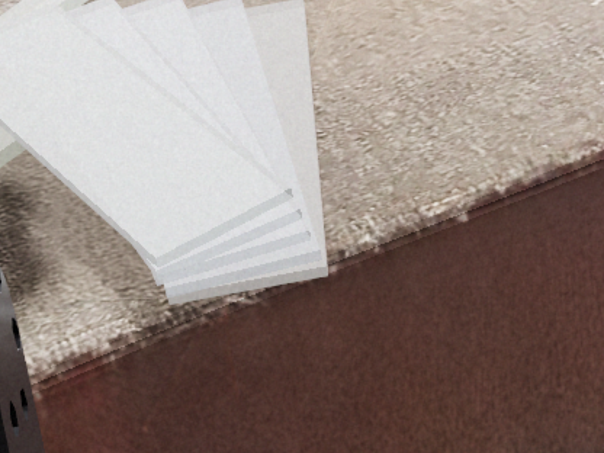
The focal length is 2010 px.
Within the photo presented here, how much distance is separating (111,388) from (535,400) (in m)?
0.137

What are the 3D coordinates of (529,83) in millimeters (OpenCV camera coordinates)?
(67, -42, 594)

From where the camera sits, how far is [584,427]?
2.014 ft

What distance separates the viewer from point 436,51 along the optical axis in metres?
0.617

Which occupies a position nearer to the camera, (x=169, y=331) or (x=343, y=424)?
(x=169, y=331)

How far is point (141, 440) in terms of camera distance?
1.801 feet

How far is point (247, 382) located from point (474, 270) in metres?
0.071

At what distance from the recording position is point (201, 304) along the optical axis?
538mm

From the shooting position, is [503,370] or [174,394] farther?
[503,370]

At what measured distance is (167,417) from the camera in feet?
1.800

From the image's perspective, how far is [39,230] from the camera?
1.886 feet

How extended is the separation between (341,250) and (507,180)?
51 millimetres

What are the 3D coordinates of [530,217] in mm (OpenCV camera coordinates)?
(64, -3, 563)

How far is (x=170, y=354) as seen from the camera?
1.766 ft

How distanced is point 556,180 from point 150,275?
116mm

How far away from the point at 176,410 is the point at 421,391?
0.076 m

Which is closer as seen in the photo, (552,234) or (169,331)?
(169,331)

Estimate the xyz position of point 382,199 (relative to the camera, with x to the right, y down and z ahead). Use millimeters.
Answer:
(22, -7, 559)

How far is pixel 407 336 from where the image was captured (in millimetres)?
568

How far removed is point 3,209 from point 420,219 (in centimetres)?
12.5

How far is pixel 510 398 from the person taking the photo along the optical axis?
0.596 meters
